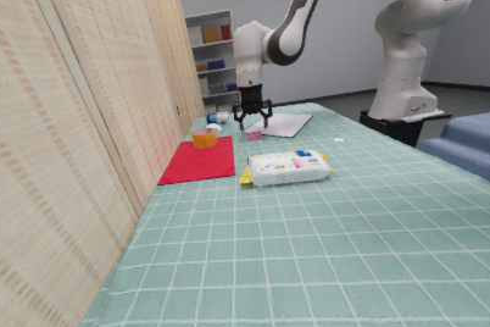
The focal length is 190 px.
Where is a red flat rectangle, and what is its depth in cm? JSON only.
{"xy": [193, 161], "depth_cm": 62.9}
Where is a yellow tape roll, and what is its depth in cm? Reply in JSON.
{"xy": [200, 140], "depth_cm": 70.5}
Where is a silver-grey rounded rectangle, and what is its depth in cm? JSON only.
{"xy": [298, 121], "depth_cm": 83.7}
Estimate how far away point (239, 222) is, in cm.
36.8
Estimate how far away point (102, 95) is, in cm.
39.2
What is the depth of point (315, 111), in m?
0.945
